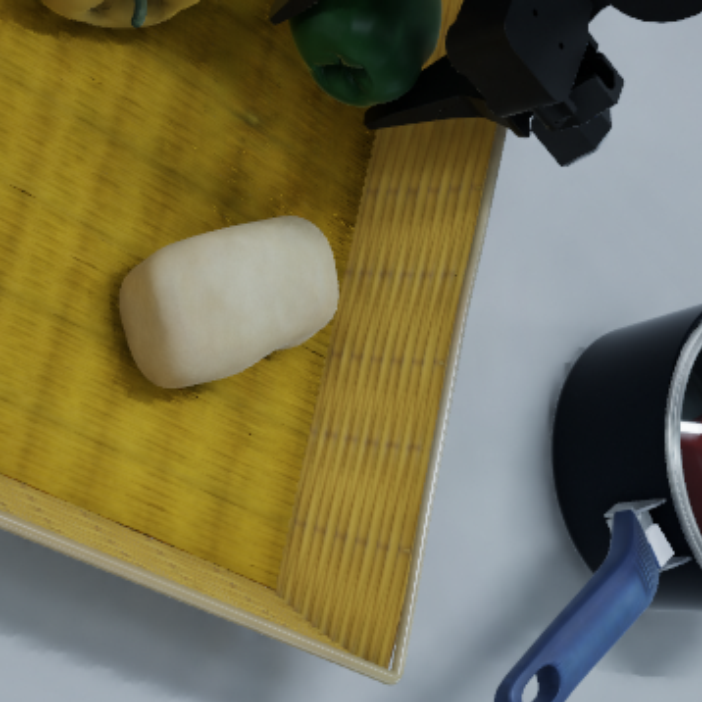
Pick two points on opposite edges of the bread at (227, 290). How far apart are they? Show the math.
Physical size: about 6.2 cm
Edges: (211, 231), (249, 366)
Apparent size = sqrt((249 - 211)^2 + (366 - 231)^2) = 140 px
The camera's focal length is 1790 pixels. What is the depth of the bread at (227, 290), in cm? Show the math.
Depth = focal length * physical size / apparent size = 1790 * 6.2 / 140 = 79.3 cm
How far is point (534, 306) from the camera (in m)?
0.975
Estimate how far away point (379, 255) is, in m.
0.877
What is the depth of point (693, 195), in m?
1.079
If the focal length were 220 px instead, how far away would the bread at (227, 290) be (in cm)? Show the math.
Depth = focal length * physical size / apparent size = 220 * 6.2 / 140 = 9.7 cm
